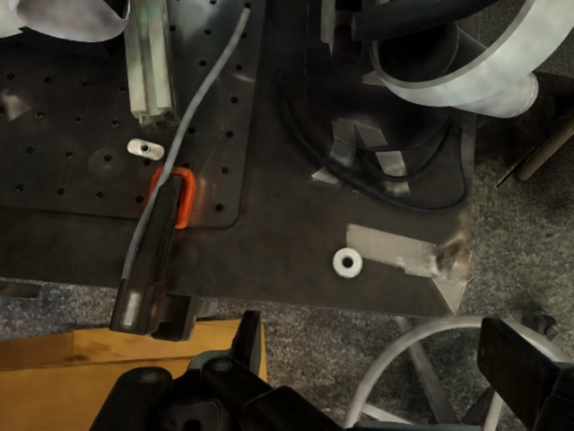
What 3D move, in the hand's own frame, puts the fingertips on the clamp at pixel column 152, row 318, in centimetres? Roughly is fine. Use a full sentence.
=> The fingertips will meet the clamp at pixel column 152, row 318 after a gripper-frame move of 11 centimetres to the left, 2 centimetres down and 4 centimetres forward.
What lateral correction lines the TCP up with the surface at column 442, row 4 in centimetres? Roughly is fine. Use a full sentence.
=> Compared with the fingertips, the surface at column 442, row 4 sits off to the side by 3 centimetres to the right.
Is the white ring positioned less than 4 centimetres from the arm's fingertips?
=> No.
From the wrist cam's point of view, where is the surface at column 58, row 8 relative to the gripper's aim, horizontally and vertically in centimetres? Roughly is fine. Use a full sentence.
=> You point straight at the surface at column 58, row 8 after moving 13 centimetres to the left and 13 centimetres up.
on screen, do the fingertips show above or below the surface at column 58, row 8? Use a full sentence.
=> The fingertips appear below the surface at column 58, row 8 in the picture.
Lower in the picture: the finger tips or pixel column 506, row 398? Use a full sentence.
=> Pixel column 506, row 398 is lower in the picture.
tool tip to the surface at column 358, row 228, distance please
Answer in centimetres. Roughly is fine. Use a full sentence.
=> The straight-line distance between the gripper tips and the surface at column 358, row 228 is 11 centimetres.
